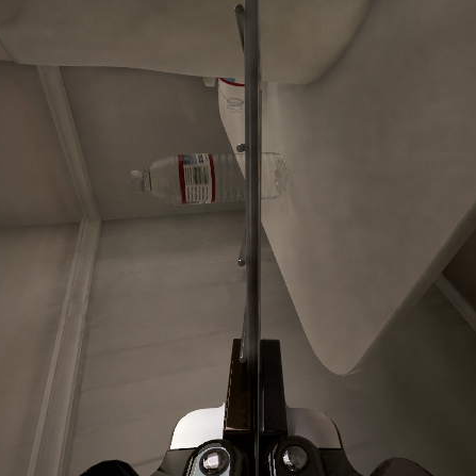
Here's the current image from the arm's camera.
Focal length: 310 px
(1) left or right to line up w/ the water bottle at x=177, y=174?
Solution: Left
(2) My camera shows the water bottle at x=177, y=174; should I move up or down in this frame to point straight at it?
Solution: Up
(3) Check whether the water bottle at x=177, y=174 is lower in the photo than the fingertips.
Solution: No
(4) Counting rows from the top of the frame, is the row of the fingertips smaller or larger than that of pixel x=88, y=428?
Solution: Smaller
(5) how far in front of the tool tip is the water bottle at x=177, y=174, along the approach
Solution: 27.4 cm
